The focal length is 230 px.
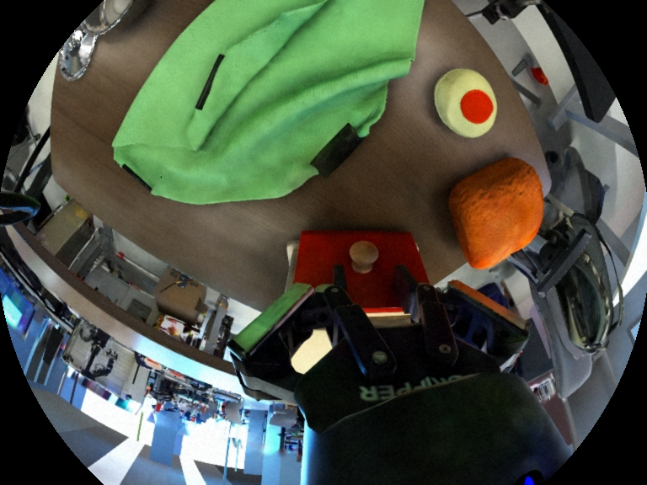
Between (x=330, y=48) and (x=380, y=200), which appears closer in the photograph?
(x=330, y=48)

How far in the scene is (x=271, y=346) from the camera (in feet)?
0.258

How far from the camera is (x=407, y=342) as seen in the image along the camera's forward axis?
0.272 ft

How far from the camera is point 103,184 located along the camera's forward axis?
0.192 m

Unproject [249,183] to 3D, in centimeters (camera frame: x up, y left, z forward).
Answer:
(5.5, 6.8, 19.7)

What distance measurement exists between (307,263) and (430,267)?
173mm

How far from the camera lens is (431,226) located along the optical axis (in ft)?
0.747

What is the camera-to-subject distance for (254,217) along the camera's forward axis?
0.228 meters

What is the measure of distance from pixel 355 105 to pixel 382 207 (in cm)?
10.2

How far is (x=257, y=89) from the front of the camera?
14.3 cm

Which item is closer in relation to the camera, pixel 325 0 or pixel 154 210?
pixel 325 0

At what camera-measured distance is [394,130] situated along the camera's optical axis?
0.165 metres

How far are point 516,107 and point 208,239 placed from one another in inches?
14.45

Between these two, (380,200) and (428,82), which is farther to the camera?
(380,200)

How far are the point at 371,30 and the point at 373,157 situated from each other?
4.28 inches

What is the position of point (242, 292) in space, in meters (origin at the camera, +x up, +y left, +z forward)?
(-0.075, 0.121, 0.317)

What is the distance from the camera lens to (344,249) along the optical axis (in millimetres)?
204
